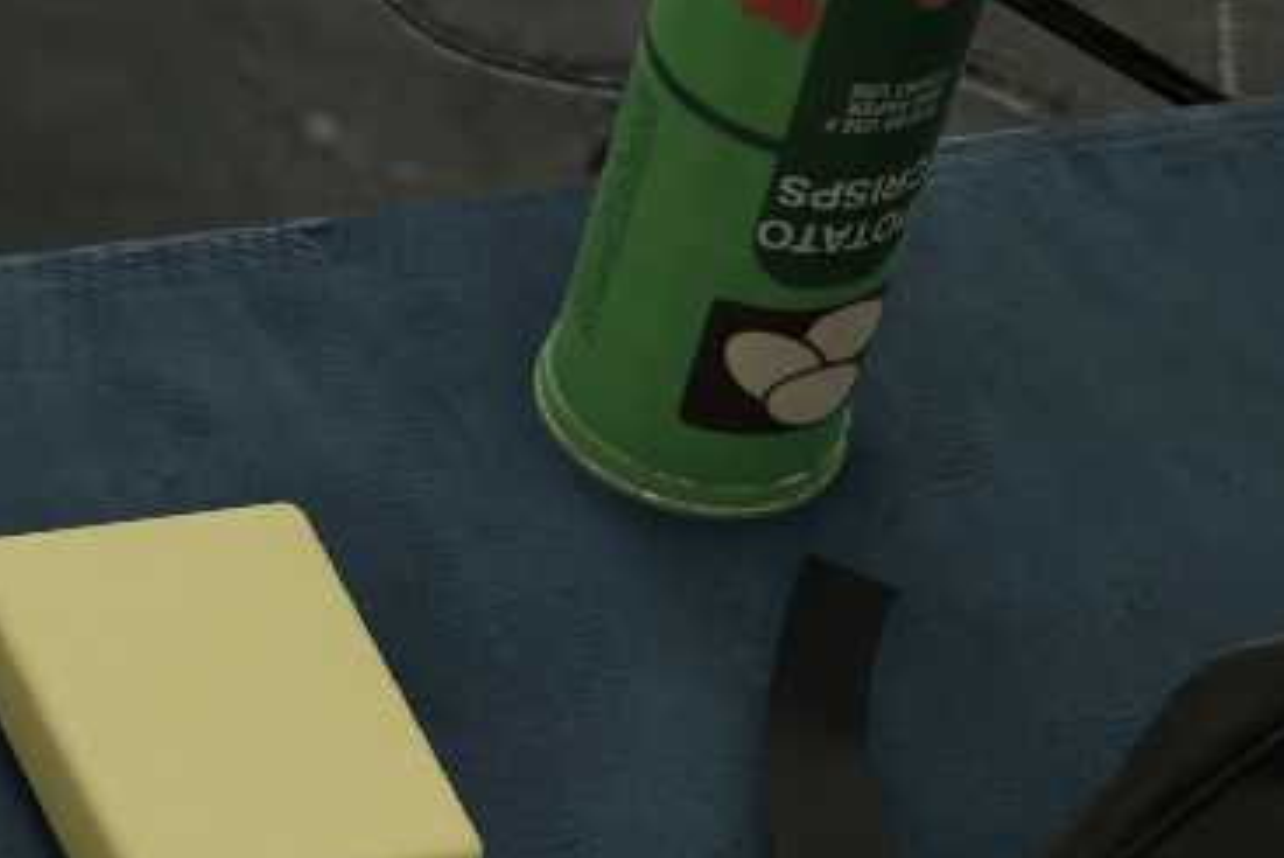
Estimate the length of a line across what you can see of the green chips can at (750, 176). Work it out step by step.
Real size: about 6.5 cm
Edges: (616, 130), (908, 231)
Size in the image = sqrt((908 - 616)^2 + (231 - 130)^2) = 309 px
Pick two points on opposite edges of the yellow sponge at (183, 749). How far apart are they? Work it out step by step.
Real size: about 7.6 cm
Edges: (49, 817), (377, 651)
Size in the image = sqrt((377 - 49)^2 + (817 - 651)^2) = 368 px
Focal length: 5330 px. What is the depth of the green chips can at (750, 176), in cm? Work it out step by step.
Distance = focal length * real size / size in the image = 5330 * 6.5 / 309 = 112.1 cm
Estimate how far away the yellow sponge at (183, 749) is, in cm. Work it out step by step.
Distance = focal length * real size / size in the image = 5330 * 7.6 / 368 = 110.1 cm
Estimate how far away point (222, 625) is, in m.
1.06
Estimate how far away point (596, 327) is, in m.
1.15
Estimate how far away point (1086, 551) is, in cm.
117.7
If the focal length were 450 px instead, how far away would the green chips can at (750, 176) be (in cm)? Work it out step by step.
Distance = focal length * real size / size in the image = 450 * 6.5 / 309 = 9.5 cm
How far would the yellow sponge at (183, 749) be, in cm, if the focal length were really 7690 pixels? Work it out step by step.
Distance = focal length * real size / size in the image = 7690 * 7.6 / 368 = 158.8 cm
